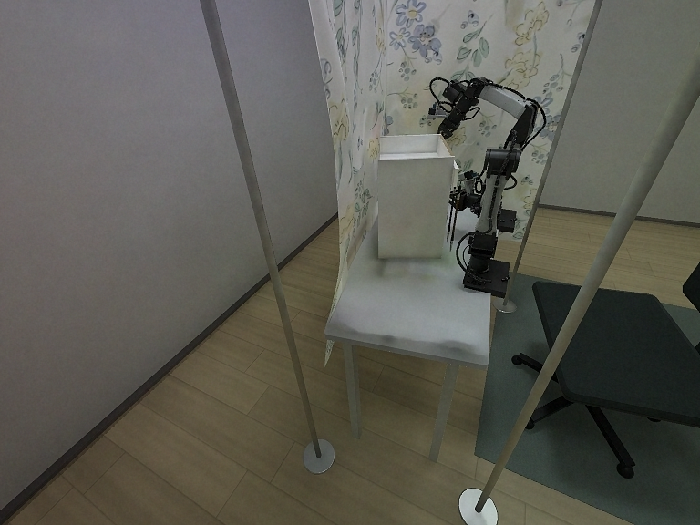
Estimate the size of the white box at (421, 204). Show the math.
True size: about 50.2 cm
Edge pixels: (421, 134), (422, 258)
Size in pixels = sqrt((422 - 421)^2 + (258 - 134)^2) = 124 px
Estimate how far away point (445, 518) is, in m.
1.133
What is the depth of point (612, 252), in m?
0.479
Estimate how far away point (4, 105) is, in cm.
97.3
